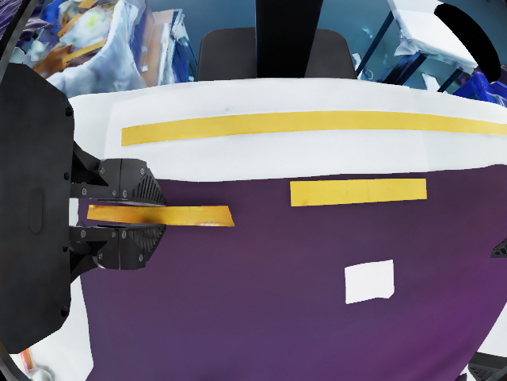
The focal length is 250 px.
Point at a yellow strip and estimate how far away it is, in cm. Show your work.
Location: (402, 187)
Opposite edges: (358, 179), (359, 203)
Span in the image = sqrt((359 - 358)**2 + (203 - 179)**2) = 24 px
Real span ~ 2.5 cm
Distance = focal length * real span / span in the image = 250 * 2.5 / 24 = 26.0 cm
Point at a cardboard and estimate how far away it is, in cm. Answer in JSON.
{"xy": [161, 47], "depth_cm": 73.1}
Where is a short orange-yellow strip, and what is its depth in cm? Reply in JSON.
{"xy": [110, 213], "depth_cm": 20.1}
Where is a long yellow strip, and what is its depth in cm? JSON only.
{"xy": [173, 132], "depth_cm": 26.0}
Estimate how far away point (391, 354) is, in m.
0.21
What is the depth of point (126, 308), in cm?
22.6
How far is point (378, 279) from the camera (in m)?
0.23
